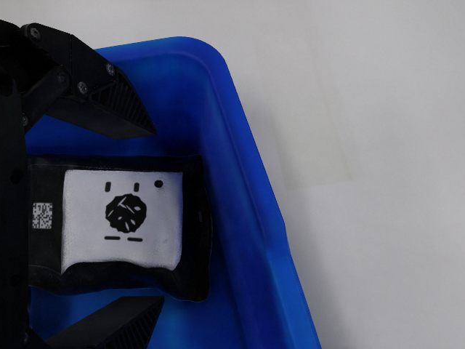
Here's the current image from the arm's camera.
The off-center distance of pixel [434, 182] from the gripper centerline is 19 cm to the right.
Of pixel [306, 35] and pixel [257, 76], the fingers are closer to pixel [257, 76].
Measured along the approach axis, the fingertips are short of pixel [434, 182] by 6 cm.
